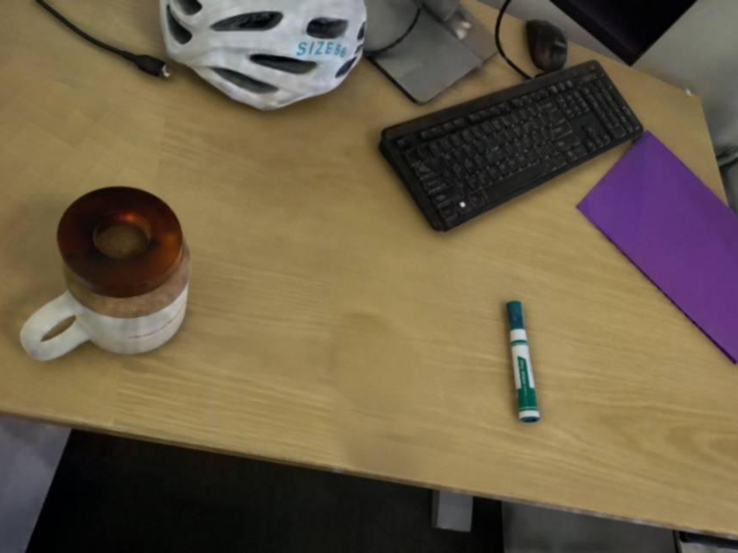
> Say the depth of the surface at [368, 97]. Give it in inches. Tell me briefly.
The camera is 26.3 inches from the surface at [368, 97].
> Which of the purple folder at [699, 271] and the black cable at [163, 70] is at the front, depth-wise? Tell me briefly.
Pretty sure it's the black cable.
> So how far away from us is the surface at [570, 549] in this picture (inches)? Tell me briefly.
41.8 inches, roughly.
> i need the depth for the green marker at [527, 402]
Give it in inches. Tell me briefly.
Depth: 21.2 inches.
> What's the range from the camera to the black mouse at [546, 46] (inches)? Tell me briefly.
The black mouse at [546, 46] sits about 31.5 inches away.
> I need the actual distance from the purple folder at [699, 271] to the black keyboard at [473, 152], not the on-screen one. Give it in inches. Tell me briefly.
Roughly 14.3 inches in a straight line.
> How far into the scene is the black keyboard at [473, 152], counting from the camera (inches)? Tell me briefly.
About 25.8 inches from the camera.
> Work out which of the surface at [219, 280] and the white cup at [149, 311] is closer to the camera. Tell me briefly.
That would be the white cup at [149, 311].
